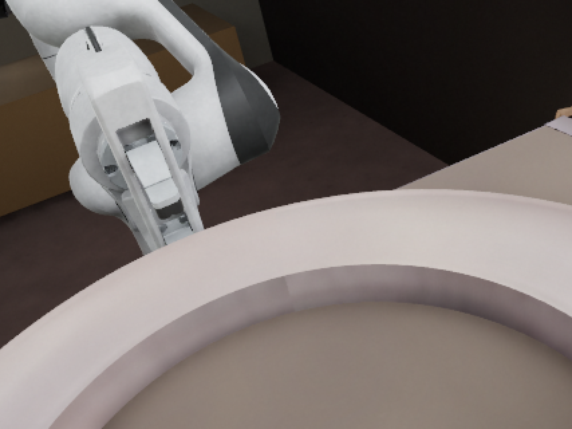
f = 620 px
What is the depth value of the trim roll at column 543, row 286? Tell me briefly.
10.8 inches or so.
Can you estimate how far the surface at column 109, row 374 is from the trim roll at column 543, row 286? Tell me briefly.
It's about 8.2 inches.
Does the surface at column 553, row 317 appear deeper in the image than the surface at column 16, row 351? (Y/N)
N.
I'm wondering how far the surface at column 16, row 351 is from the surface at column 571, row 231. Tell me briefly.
I get 11.4 inches.
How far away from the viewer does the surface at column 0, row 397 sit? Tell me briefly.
Somewhere near 11.7 inches.
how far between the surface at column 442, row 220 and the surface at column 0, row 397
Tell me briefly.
It comes to 9.5 inches.
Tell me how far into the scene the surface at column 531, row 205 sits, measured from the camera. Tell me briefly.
I'd say 12.9 inches.
